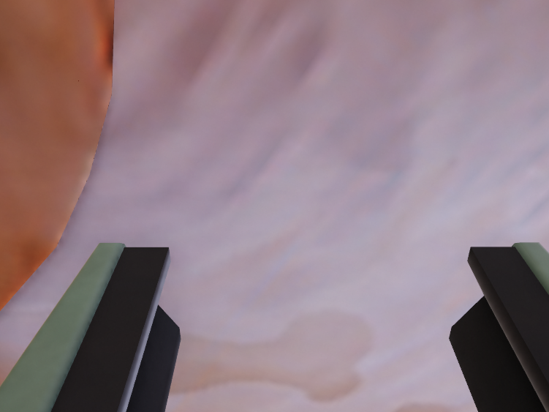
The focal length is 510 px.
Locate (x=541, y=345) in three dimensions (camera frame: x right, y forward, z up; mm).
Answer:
(35, 66, -18)

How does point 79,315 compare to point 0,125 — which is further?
point 0,125

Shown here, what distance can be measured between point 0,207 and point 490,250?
10.0 centimetres

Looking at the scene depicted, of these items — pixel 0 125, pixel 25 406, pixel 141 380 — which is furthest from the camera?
pixel 0 125

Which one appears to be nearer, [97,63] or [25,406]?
[25,406]

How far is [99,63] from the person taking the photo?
0.315ft

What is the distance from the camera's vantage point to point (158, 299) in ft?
0.26

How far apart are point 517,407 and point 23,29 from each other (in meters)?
0.10

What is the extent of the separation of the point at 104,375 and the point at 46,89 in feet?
0.20

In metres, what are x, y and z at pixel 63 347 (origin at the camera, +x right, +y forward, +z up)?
(-0.027, 0.065, -0.018)

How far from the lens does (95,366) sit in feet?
0.21

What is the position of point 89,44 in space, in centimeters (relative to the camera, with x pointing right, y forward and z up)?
(-3.4, 9.4, 3.0)

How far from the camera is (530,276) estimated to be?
0.08 metres

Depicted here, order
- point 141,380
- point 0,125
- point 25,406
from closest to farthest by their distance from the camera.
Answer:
point 25,406
point 141,380
point 0,125

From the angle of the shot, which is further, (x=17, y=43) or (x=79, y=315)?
(x=17, y=43)

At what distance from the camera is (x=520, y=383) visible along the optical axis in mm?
76

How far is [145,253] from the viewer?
0.08 meters

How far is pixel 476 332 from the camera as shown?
88 millimetres

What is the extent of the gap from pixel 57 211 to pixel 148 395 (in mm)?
53

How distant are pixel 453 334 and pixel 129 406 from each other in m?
0.06

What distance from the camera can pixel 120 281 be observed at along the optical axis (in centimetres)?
7.8

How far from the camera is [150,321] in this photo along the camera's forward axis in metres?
0.07

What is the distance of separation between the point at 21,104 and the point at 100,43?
2.1cm
